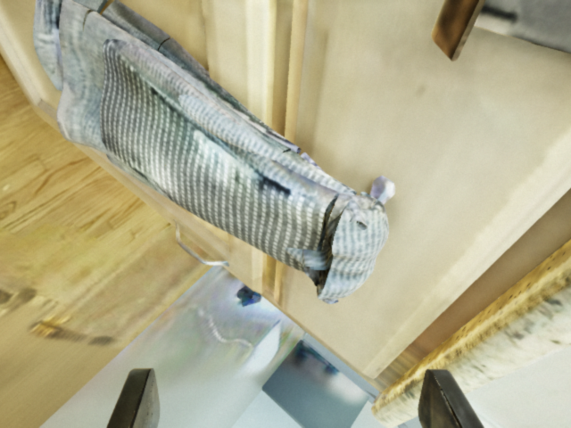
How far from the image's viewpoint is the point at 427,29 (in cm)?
15.3

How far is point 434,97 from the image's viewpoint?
0.553 ft

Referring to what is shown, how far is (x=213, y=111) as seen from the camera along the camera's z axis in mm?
241

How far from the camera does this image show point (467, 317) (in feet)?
0.882

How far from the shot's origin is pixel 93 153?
0.587 m

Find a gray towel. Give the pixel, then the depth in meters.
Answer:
(155, 114), 0.268 meters

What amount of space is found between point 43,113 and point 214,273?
1.515 meters

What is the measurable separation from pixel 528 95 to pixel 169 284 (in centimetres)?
174.7

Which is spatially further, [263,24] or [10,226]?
[10,226]

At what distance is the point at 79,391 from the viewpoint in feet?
5.257

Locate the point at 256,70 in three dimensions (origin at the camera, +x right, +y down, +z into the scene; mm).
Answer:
(-19, -90, 234)

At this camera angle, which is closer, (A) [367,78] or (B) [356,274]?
(A) [367,78]

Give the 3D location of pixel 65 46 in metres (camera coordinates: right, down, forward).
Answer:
(-0.185, -0.141, 0.303)

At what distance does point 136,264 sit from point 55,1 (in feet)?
4.109

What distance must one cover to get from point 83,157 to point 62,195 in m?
0.123

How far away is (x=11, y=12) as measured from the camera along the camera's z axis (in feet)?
1.529

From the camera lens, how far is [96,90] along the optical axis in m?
0.322

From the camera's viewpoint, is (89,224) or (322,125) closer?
(322,125)
